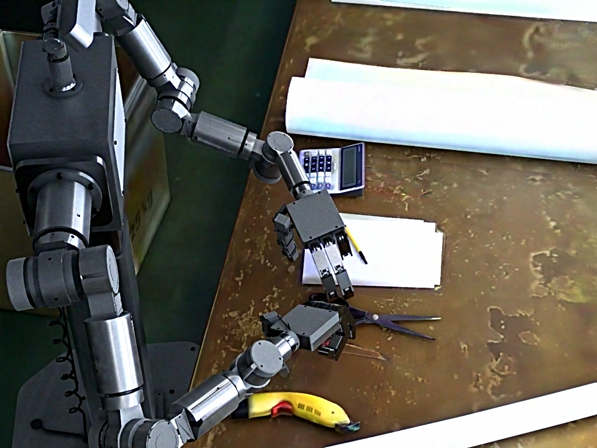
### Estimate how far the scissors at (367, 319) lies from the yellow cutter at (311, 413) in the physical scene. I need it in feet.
about 1.0 feet

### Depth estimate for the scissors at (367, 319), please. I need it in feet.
about 8.2 feet

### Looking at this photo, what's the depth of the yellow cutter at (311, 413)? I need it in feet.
about 7.5 feet

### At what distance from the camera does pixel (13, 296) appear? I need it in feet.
about 6.2 feet

